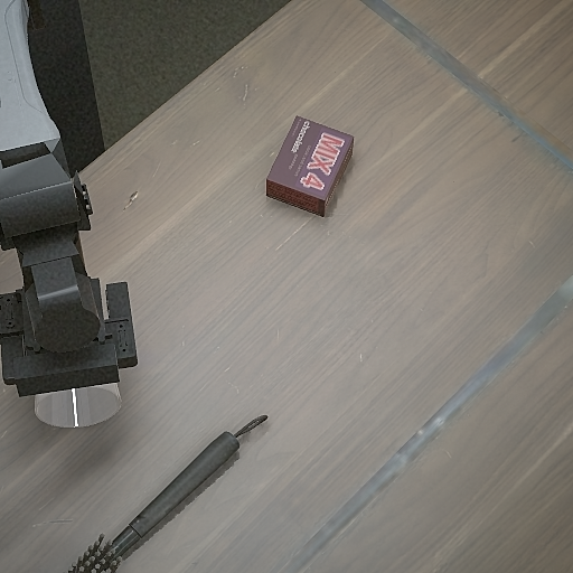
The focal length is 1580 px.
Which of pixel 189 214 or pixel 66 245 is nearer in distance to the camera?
pixel 66 245

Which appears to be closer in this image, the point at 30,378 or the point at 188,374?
the point at 30,378

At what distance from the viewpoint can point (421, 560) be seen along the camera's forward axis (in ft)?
5.005

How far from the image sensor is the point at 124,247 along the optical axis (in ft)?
5.451

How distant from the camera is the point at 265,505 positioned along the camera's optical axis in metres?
1.546

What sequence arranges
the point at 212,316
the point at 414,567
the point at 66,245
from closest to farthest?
the point at 66,245, the point at 414,567, the point at 212,316

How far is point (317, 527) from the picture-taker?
1537 mm

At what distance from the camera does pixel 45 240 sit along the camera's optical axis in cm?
137.0

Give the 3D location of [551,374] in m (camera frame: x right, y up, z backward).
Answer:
(0.270, -0.090, -1.609)

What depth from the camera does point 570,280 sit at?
5.426 feet

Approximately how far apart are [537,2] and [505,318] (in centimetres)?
39.8

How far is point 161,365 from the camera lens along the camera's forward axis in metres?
1.606

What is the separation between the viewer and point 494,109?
5.711ft

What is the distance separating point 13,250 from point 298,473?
385 millimetres

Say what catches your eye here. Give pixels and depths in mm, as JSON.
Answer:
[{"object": "gray brush", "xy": [121, 545], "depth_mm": 1512}, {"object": "purple pudding box", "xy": [319, 175], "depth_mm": 1658}]

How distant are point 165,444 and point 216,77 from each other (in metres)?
0.432

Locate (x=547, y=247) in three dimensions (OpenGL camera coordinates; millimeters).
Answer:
(277, 41, -1670)

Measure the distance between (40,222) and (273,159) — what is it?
1.386 ft
